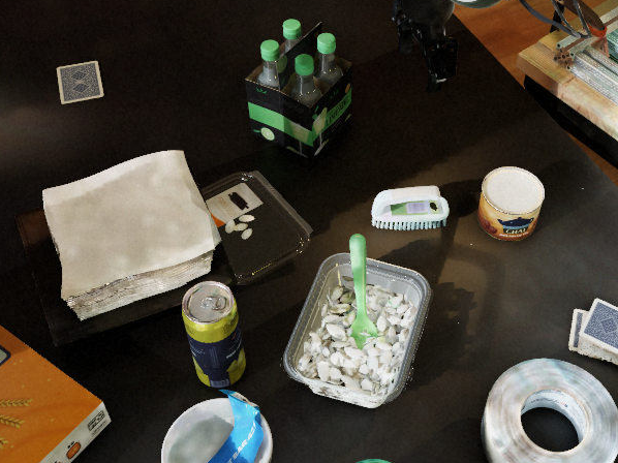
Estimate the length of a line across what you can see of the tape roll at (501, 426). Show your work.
Actual span ≈ 15.3 cm
Edge pixels: (486, 399), (613, 462)
Apparent span = sqrt((613 - 486)^2 + (462 - 399)^2) = 142 px
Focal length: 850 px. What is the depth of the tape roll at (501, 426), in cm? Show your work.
Depth = focal length * actual span / apparent span = 850 * 15.3 / 142 = 91.6 cm
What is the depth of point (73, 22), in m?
1.440
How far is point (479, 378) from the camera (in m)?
1.037
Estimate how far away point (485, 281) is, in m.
1.135
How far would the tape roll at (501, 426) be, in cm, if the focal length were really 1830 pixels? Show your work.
Depth = focal length * actual span / apparent span = 1830 * 15.3 / 142 = 197.2 cm
